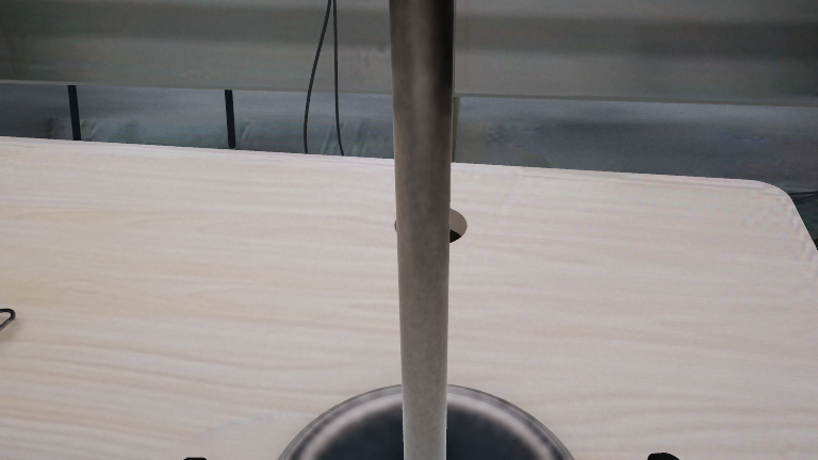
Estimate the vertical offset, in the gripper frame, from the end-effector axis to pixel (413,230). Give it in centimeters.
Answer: Down 2.0 centimeters
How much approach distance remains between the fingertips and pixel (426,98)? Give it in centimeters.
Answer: Approximately 12.2 centimeters
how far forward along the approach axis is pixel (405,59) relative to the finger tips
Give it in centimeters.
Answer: Approximately 12.1 centimeters
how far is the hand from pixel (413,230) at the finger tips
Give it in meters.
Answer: Approximately 0.133 meters
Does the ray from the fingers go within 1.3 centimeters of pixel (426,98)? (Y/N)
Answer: N
